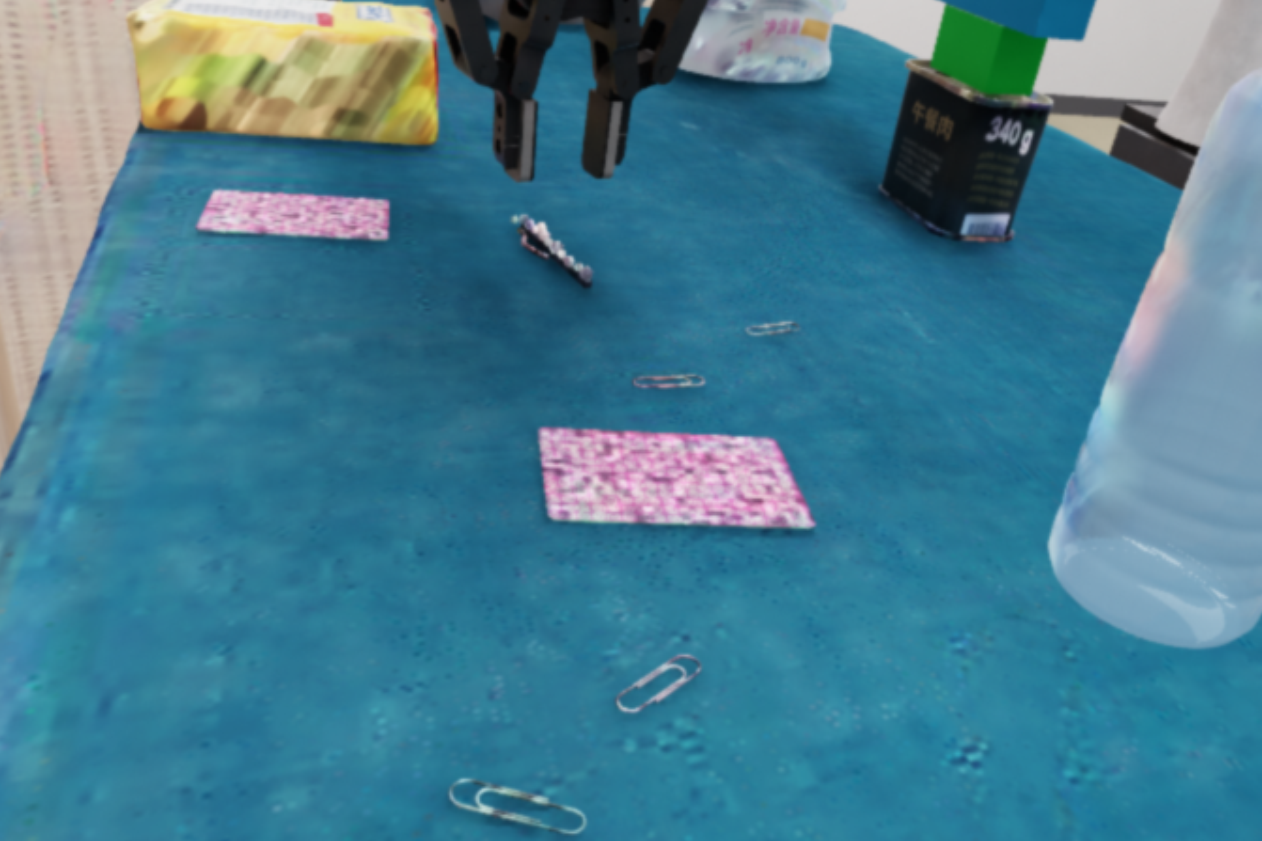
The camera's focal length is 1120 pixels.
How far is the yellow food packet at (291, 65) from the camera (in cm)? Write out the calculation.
Physical size ≈ 17.0 cm
Edge pixels: (133, 57), (437, 74)
Size in the image = sqrt((437 - 133)^2 + (74 - 57)^2) = 304 px
Depth = focal length * physical size / size in the image = 1120 * 17.0 / 304 = 62.6 cm
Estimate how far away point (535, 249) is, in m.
0.548
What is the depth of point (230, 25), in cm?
63.0
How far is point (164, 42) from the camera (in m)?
0.628
